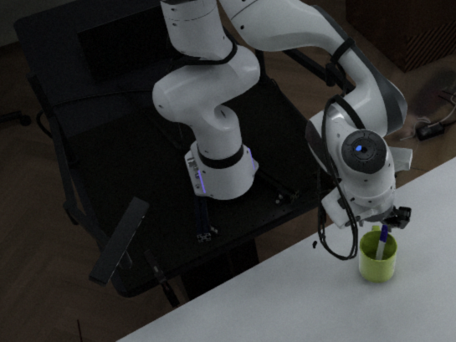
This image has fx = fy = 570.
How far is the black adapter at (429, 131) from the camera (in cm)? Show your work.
Physical size ≈ 13.6 cm
Endpoints: (415, 136), (444, 127)
Size in pixels = √((444 - 415)² + (136 - 127)²) = 30 px
Distance from the camera = focal length × physical size / size in pixels = 570 × 13.6 / 30 = 258.4 cm
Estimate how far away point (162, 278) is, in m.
1.331
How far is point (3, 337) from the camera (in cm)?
211.7
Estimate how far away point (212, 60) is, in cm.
119.6
